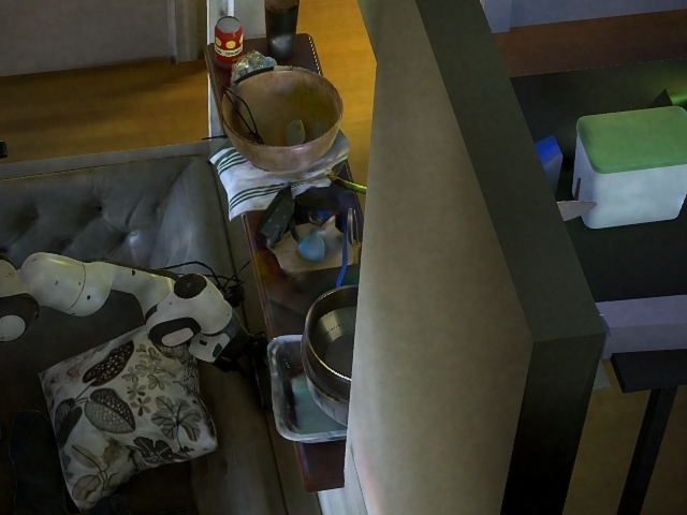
[request] Checking: how far is the flat paper bag near x=283, y=247 from my camera right now?
(A) 9.98 m
(B) 4.00 m
(C) 6.32 m
(D) 2.53 m
[reply] (B)
[request] How far into the scene is the turquoise spoon near x=311, y=250, counting from the camera?
(A) 6.94 m
(B) 3.98 m
[reply] (B)
[request] What depth does the camera see the patterned pillow near x=118, y=382 at?
(A) 4.22 m
(B) 2.49 m
[reply] (A)
[request] distance camera the black tumbler near x=283, y=13
(A) 1.38 m
(B) 4.28 m
(C) 2.94 m
(D) 2.02 m
[reply] (B)
[request] What's the camera-distance offset of the red can near x=223, y=48 beyond pixel x=388, y=446?
(A) 1.19 m
(B) 0.40 m
(C) 0.69 m
(D) 0.23 m
[reply] (A)
[request] I need to know: is pixel x=139, y=456 over 10 m from the camera?
(A) Yes
(B) No
[reply] (B)
[request] Which is the more distant of pixel x=110, y=359 and pixel x=43, y=89?
(A) pixel x=110, y=359
(B) pixel x=43, y=89
[reply] (B)
[request] Please report the distance between the lens and pixel x=349, y=267.
(A) 2.46 m
(B) 6.44 m
(C) 10.40 m
(D) 3.98 m
[reply] (D)
